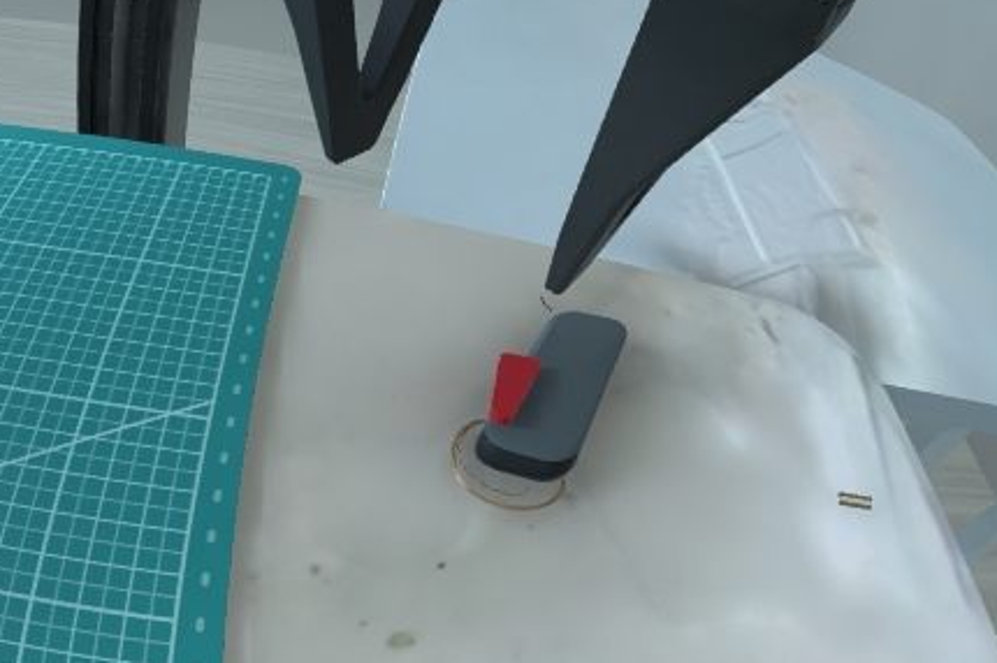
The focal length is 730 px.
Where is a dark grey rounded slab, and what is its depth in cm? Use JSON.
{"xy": [534, 416], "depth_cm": 17.8}
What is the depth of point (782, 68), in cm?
7.9
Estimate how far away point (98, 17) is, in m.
0.515
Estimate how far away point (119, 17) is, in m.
0.512
